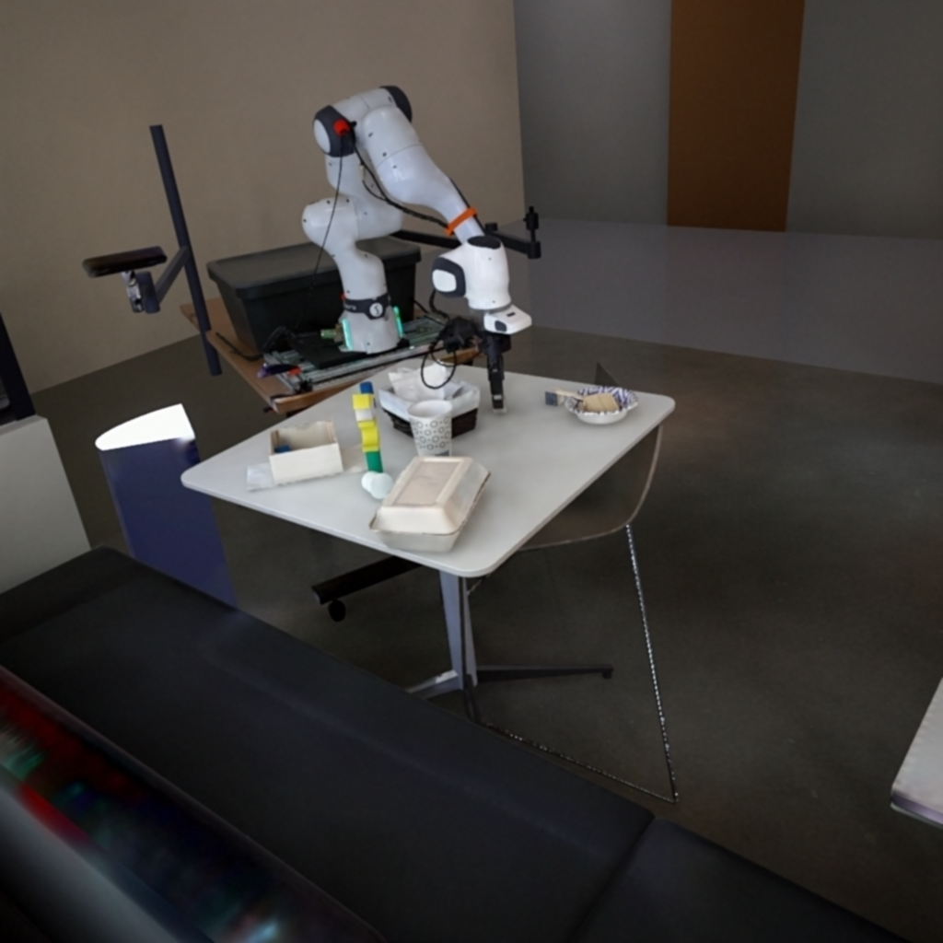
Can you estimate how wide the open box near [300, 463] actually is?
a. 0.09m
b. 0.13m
b.
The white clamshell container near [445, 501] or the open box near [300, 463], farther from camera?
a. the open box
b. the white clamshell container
a.
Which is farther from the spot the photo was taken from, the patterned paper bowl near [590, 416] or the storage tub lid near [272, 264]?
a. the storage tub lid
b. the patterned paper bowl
a.
